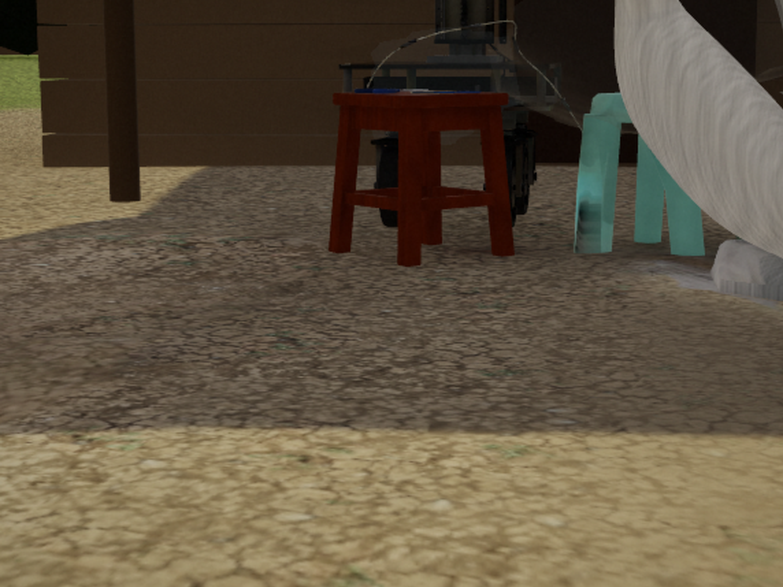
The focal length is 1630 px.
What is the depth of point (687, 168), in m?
2.715
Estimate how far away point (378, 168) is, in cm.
371.8
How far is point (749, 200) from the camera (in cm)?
264.7
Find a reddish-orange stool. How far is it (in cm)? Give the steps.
Pixel: (414, 129)
Edges: (334, 179), (507, 179)
Span in the image = 507 - 334 = 173 px
True span ≈ 35.7 cm
Depth = focal length · true span / span in the image = 1630 · 35.7 / 173 = 336.4 cm
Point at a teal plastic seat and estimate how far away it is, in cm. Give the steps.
Pixel: (600, 188)
Edges: (591, 253), (601, 120)
Span in the image = √((601 - 591)² + (253 - 120)²) = 133 px
True span ≈ 26.9 cm
Depth = focal length · true span / span in the image = 1630 · 26.9 / 133 = 329.7 cm
